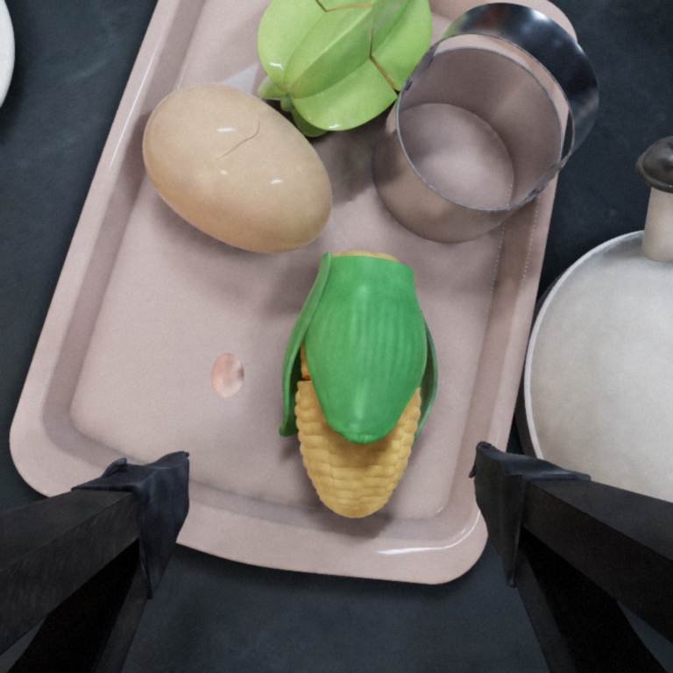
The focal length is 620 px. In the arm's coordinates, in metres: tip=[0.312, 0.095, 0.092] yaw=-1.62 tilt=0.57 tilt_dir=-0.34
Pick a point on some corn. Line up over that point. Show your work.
Corn: at (372, 344)
Where the gripper would land: (309, 455)
Gap right in the image ≈ 0.015 m
Gap up in the image ≈ 0.029 m
Image right, in the arm's axes = (cos(yaw), sin(yaw)) = (cos(-1.62), sin(-1.62)) = (-0.049, -0.999)
Image up, in the arm's axes = (-sin(yaw), cos(yaw)) = (0.999, -0.049)
Move = gap right · image right + gap up · image up = 0.015 · (-0.049, -0.999) + 0.029 · (0.999, -0.049) = (0.028, -0.016) m
New position = tip + move = (0.312, 0.095) + (0.028, -0.016) = (0.340, 0.079) m
Length of the move = √(0.028² + (-0.016)²) = 0.032 m
Already lined up (within 0.02 m)? 0.032 ≥ 0.02, so no
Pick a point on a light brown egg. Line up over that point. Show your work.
Light brown egg: at (257, 201)
Where the gripper would land: (309, 455)
Gap right in the image ≈ -0.016 m
Gap up in the image ≈ 0.069 m
Image right, in the arm's axes = (cos(yaw), sin(yaw)) = (cos(-1.62), sin(-1.62)) = (-0.049, -0.999)
Image up, in the arm's axes = (-sin(yaw), cos(yaw)) = (0.999, -0.049)
Move = gap right · image right + gap up · image up = -0.016 · (-0.049, -0.999) + 0.069 · (0.999, -0.049) = (0.070, 0.013) m
New position = tip + move = (0.312, 0.095) + (0.070, 0.013) = (0.382, 0.108) m
Length of the move = √(0.070² + 0.013²) = 0.071 m
Already lined up (within 0.02 m)? 0.071 ≥ 0.02, so no
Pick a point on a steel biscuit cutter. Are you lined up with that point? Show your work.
Steel biscuit cutter: at (492, 71)
Where the gripper would land: (309, 455)
Gap right in the image ≈ 0.062 m
Gap up in the image ≈ 0.126 m
Image right, in the arm's axes = (cos(yaw), sin(yaw)) = (cos(-1.62), sin(-1.62)) = (-0.049, -0.999)
Image up, in the arm's axes = (-sin(yaw), cos(yaw)) = (0.999, -0.049)
Move = gap right · image right + gap up · image up = 0.062 · (-0.049, -0.999) + 0.126 · (0.999, -0.049) = (0.123, -0.068) m
New position = tip + move = (0.312, 0.095) + (0.123, -0.068) = (0.435, 0.027) m
Length of the move = √(0.123² + (-0.068)²) = 0.141 m
Lined up (within 0.02 m)? 0.141 ≥ 0.02, so no
